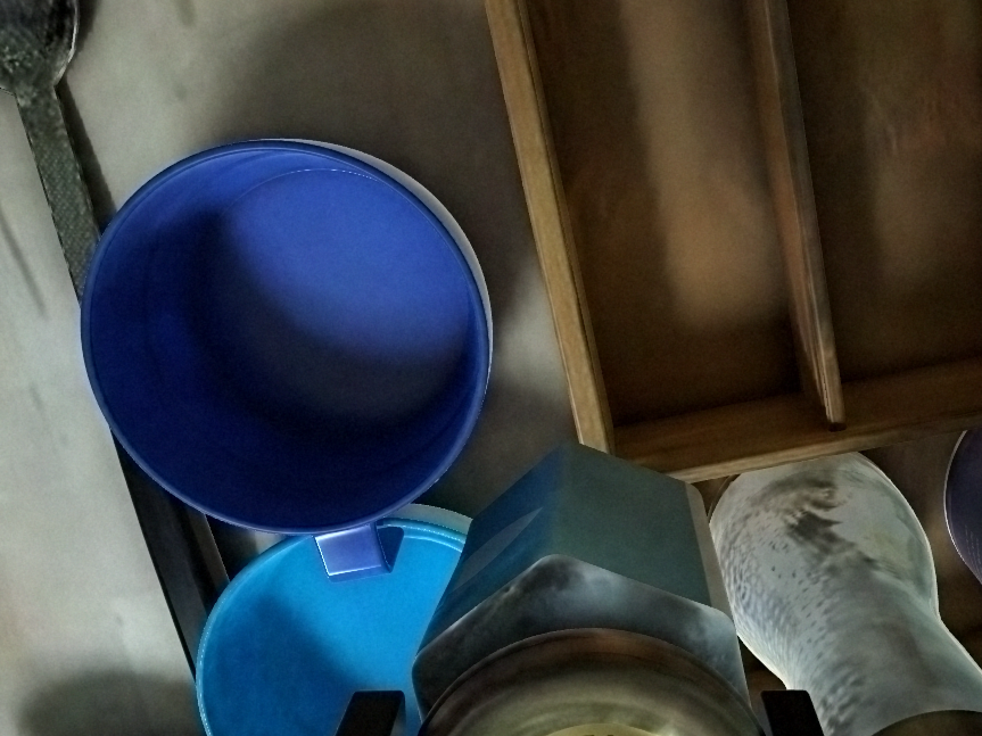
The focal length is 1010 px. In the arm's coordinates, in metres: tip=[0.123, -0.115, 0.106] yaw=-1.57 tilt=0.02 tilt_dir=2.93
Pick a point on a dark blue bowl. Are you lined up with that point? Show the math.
Dark blue bowl: at (314, 340)
Where the gripper would land: (580, 569)
Error right in the image ≈ -0.083 m
Error up in the image ≈ 0.016 m
Image right, in the arm's axes = (cos(yaw), sin(yaw)) = (cos(-1.57), sin(-1.57)) = (0.001, -1.000)
Image up, in the arm's axes = (-sin(yaw), cos(yaw)) = (1.000, 0.001)
Move = error right × image right + error up × image up = -0.083 × (0.001, -1.000) + 0.016 × (1.000, 0.001) = (0.016, 0.083) m
Target = tip + move = (0.123, -0.115) + (0.016, 0.083) = (0.139, -0.032) m
Distance to move = √(0.016² + 0.083²) = 0.085 m
Lined up (within 0.02 m)? 0.085 ≥ 0.02, so no
